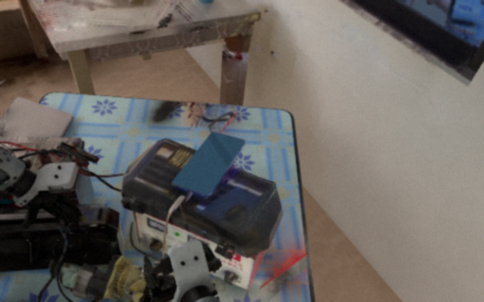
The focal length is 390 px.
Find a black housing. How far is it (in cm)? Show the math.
Position in the image: (250, 208)
Opposite edges: (127, 167), (275, 231)
Size in the image = √((275 − 127)² + (231 − 167)²) = 161 px
Actual size ≈ 33.4 cm
Depth = focal length × actual size ÷ size in the image = 390 × 33.4 ÷ 161 = 80.9 cm
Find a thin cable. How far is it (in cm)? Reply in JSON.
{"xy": [170, 213], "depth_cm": 73.9}
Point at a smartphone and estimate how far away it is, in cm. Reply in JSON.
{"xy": [210, 161], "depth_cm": 82.7}
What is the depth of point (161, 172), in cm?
81.2
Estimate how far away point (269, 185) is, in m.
0.805
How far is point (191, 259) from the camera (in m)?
0.559
